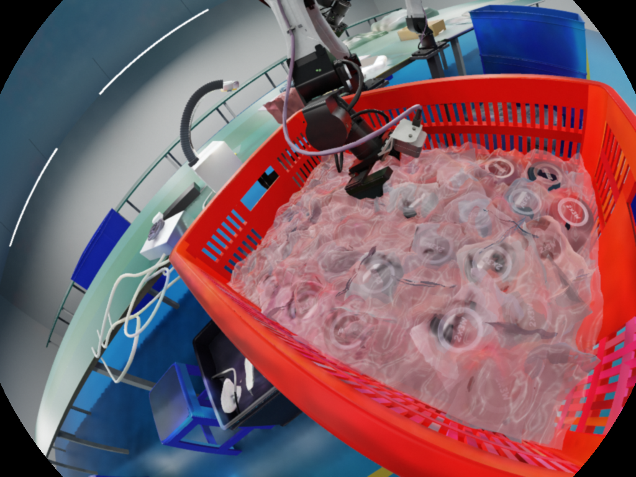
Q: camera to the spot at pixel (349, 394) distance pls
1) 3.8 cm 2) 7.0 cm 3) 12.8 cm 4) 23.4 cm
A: 3
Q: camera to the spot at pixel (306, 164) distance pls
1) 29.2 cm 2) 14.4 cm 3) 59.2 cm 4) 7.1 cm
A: 3
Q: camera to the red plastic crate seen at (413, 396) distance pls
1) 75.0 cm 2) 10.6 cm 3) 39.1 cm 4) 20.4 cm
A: 4
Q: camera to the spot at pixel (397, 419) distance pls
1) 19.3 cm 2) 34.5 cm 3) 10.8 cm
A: 3
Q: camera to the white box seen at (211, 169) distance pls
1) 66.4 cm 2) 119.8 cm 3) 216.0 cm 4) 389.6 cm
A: 1
